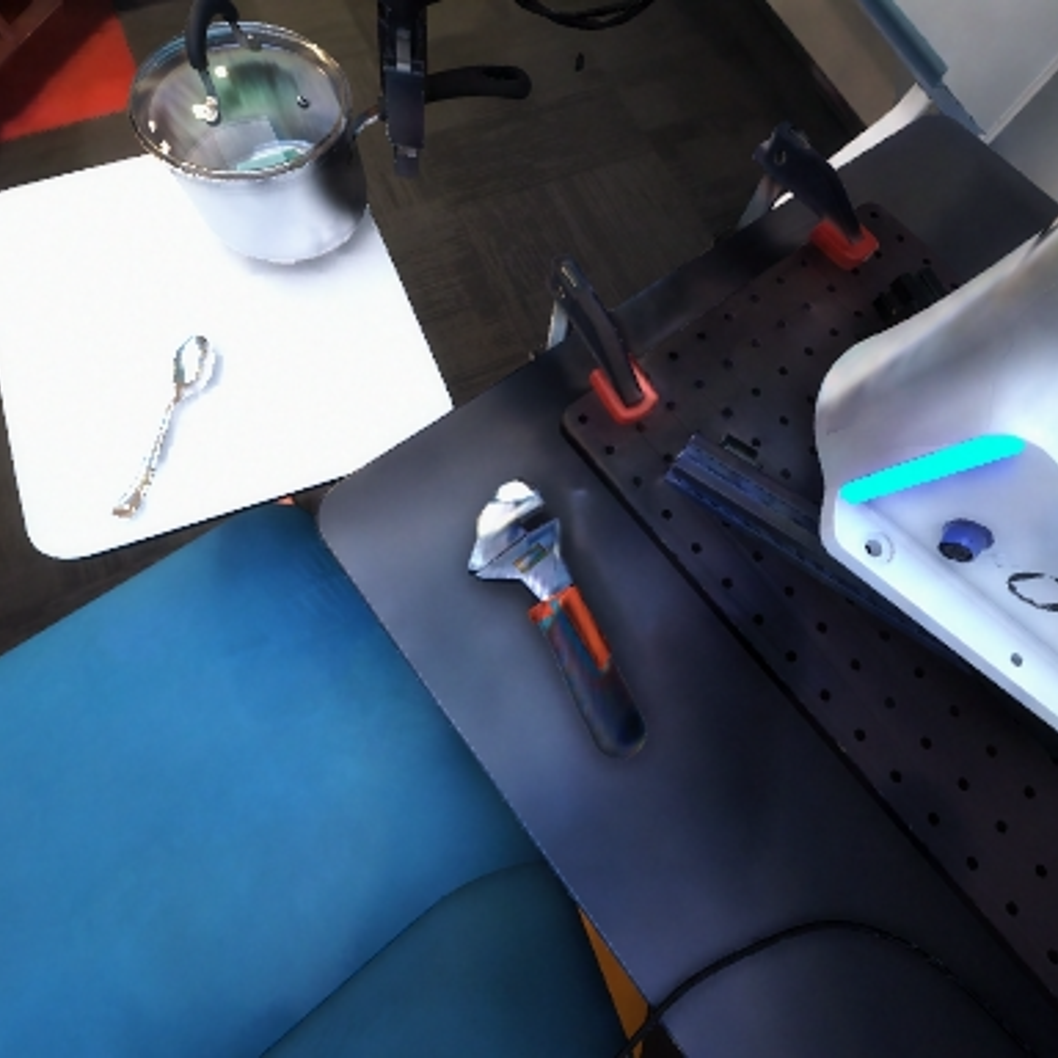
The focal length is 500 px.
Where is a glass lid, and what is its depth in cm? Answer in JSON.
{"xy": [282, 117], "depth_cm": 39.7}
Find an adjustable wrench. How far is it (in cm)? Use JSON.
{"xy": [535, 568], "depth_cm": 27.2}
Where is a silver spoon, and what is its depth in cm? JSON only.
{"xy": [188, 373], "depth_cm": 45.0}
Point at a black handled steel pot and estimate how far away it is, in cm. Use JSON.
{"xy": [318, 210], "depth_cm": 44.6}
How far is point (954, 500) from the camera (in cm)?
20.7
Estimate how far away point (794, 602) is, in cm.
28.2
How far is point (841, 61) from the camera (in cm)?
148.7
